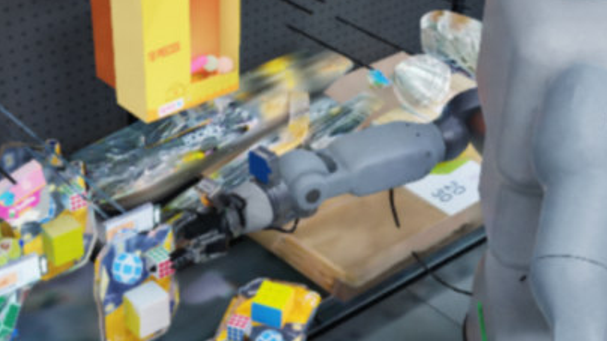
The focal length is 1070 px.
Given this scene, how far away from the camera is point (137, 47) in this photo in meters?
1.445

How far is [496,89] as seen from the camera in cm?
136.2

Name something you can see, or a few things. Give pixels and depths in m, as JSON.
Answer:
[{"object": "hanging pack", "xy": [3, 205], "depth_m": 1.386}]

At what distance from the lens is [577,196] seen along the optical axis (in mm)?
1121

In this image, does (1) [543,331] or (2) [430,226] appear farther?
(2) [430,226]

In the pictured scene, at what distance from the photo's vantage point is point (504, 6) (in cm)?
135.2

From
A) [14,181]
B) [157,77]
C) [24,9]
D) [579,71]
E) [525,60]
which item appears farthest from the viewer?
[24,9]

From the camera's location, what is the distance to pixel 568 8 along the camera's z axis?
128.3 cm

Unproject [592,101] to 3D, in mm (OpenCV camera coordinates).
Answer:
(303, -72, 1146)

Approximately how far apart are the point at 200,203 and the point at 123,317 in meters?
0.310

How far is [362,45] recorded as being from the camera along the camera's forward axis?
2.366 metres

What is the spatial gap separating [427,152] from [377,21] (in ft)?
2.276

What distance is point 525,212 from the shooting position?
1407 millimetres

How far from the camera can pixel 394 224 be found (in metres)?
1.886

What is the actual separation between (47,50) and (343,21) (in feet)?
2.256

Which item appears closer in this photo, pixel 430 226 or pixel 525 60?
pixel 525 60

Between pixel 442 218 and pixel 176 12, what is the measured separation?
2.254ft

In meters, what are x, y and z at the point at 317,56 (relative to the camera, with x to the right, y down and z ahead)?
(0.028, -0.223, 2.109)
